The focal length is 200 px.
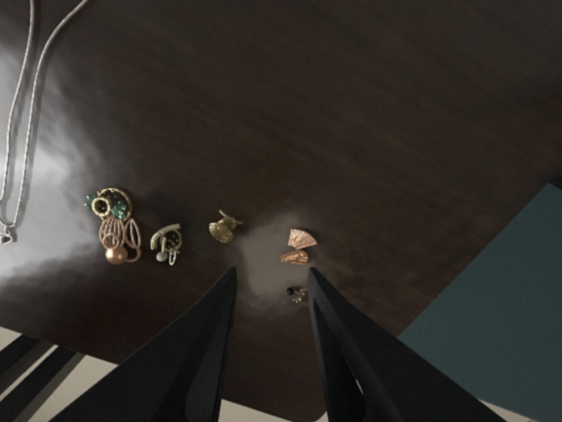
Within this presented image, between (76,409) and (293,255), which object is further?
(293,255)

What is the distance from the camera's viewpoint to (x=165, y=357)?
0.046 m

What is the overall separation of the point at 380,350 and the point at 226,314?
65mm

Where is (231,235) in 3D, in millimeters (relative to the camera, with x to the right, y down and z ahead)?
(-38, 21, 149)

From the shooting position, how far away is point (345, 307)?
0.070 meters

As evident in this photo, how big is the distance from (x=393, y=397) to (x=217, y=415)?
0.070 metres

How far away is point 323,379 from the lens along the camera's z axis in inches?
3.22

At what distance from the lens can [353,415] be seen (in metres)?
0.072

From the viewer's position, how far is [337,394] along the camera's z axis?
7.6 centimetres

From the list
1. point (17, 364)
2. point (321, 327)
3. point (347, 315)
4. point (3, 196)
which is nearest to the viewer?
point (347, 315)

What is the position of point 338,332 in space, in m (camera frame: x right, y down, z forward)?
(0.018, 0.040, 0.065)

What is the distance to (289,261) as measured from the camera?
164 millimetres

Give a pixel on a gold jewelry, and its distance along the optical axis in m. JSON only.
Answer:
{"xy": [160, 257], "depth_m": 0.152}

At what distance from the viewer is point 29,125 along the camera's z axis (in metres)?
0.125

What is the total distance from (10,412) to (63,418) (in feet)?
2.457

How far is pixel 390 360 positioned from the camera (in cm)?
4.9

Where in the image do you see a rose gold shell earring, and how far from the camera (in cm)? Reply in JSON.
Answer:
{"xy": [301, 240], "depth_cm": 15.8}

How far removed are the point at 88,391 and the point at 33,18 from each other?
0.194 meters

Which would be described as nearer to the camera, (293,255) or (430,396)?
(430,396)

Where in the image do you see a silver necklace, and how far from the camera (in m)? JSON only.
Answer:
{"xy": [47, 46], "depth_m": 0.113}

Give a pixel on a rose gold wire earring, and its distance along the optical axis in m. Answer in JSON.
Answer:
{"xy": [105, 243], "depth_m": 0.145}
